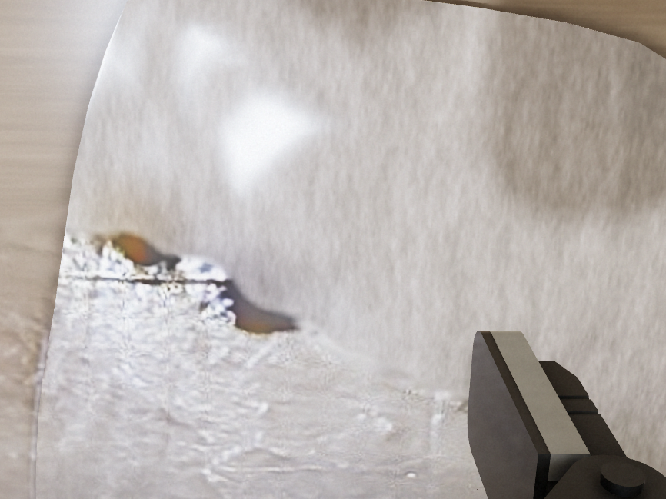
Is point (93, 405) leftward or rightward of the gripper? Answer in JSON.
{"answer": "left"}
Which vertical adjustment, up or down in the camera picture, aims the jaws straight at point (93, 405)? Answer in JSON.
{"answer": "down"}
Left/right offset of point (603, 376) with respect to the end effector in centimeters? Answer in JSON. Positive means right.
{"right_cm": 18.8}
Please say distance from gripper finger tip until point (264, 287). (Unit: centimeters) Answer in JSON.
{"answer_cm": 31.3}
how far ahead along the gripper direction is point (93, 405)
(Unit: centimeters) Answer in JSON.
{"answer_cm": 29.8}
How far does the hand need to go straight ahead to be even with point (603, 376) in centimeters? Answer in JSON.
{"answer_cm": 29.8}
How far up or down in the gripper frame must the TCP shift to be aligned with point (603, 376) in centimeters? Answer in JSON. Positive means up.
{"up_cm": -17.4}
